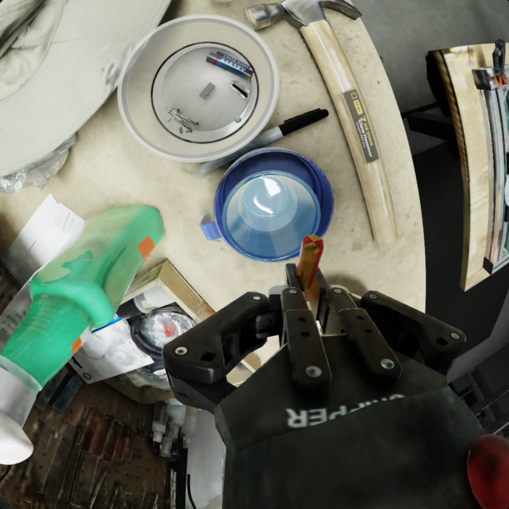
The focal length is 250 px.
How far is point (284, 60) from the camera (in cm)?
17.9
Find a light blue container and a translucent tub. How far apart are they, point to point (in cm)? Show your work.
Light blue container: at (285, 216), depth ~ 24.4 cm
Translucent tub: at (149, 63), depth ~ 15.0 cm
Difference across the image ~ 17.0 cm
Depth difference = 24.4 - 15.0 = 9.4 cm
Total distance = sqrt(difference across the image**2 + depth difference**2) = sqrt(17.0**2 + 9.4**2) = 19.4 cm
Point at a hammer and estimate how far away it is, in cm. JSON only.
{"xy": [303, 14], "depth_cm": 13.8}
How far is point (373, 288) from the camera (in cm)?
33.1
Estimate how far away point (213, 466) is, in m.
0.541
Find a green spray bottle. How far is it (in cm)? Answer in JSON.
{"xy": [44, 340], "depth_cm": 10.4}
